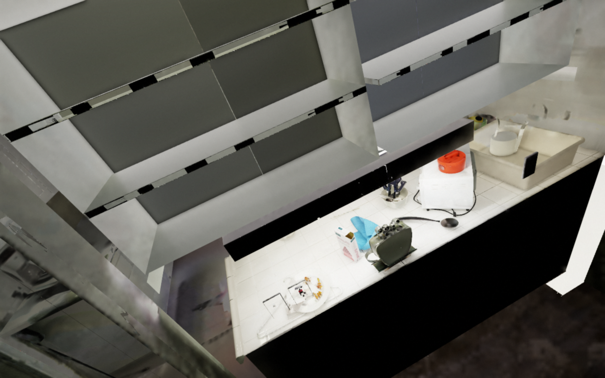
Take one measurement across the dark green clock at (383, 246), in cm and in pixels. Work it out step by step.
Physical span: about 22.6 cm
Edges: (365, 258), (411, 230)
Span in pixels = sqrt((411 - 365)^2 + (258 - 230)^2) = 54 px
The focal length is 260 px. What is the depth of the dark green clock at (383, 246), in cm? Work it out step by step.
Distance = focal length * physical span / span in pixels = 260 * 22.6 / 54 = 108.8 cm
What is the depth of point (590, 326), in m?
1.523
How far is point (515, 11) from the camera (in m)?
0.879
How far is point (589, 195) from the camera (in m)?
1.442
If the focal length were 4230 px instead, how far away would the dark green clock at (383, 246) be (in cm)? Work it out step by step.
Distance = focal length * physical span / span in pixels = 4230 * 22.6 / 54 = 1770.3 cm
